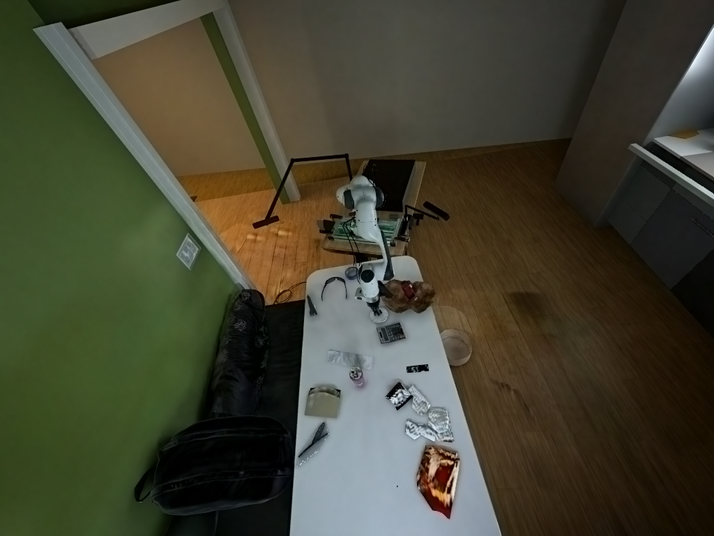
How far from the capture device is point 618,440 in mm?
1649

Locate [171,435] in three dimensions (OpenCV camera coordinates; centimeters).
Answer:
(-86.5, 78.0, 130.9)

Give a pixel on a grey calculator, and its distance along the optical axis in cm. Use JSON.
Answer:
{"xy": [384, 333], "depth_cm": 152.4}

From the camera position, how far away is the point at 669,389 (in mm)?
1771

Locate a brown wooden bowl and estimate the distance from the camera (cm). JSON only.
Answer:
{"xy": [423, 296], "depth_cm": 164.0}

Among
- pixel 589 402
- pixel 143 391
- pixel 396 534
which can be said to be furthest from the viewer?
pixel 589 402

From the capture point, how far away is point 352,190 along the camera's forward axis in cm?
145.8

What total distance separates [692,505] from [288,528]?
2.03m

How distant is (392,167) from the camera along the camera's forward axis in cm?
244.6

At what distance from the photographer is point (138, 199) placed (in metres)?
1.31

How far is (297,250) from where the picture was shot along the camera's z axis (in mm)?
3184

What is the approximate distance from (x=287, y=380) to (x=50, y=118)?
60.59 inches

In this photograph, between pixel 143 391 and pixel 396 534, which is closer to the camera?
pixel 396 534

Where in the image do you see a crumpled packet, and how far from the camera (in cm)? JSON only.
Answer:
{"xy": [436, 475], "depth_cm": 108.9}

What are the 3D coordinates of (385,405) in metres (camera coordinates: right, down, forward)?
(0.135, 0.638, 1.305)

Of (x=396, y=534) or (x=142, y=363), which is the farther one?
(x=142, y=363)

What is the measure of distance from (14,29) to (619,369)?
338.9 centimetres

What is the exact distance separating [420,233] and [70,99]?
2701mm

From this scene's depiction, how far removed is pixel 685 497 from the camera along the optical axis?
4.769 ft

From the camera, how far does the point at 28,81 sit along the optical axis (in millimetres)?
939

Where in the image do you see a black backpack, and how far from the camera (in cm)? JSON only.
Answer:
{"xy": [236, 456], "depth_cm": 119.5}
